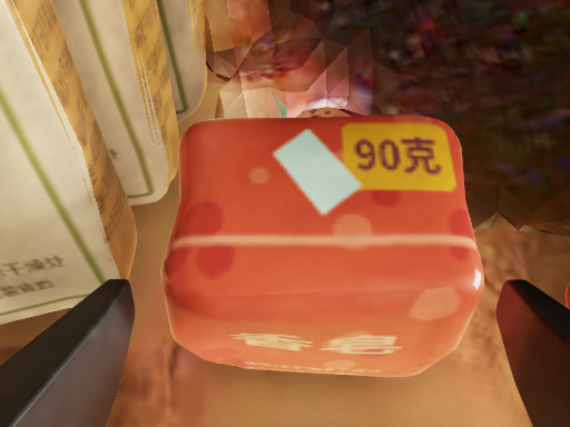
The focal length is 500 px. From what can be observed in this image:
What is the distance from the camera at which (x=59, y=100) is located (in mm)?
99

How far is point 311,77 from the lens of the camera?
16.8 cm

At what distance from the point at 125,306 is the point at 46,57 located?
51mm

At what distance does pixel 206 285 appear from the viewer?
9.5 centimetres

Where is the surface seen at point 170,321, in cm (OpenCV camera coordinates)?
(-2.5, 2.4, 11.1)

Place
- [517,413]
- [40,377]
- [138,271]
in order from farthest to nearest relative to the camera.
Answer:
[138,271] > [517,413] > [40,377]

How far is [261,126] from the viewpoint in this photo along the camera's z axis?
0.12 m

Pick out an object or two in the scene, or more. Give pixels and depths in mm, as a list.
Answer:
- red packet (390, 280): 95 mm

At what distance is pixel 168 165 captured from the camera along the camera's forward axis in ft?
0.51

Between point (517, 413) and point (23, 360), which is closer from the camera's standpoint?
point (23, 360)

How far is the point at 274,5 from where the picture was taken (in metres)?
0.17

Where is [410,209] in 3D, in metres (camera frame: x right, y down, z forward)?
(0.025, -0.001, 0.102)

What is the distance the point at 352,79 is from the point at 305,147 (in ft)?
0.22

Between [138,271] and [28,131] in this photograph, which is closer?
[28,131]

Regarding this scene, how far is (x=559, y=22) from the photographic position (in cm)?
12.2

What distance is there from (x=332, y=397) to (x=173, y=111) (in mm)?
99

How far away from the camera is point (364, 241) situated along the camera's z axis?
0.323 ft

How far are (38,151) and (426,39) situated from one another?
10.9 cm
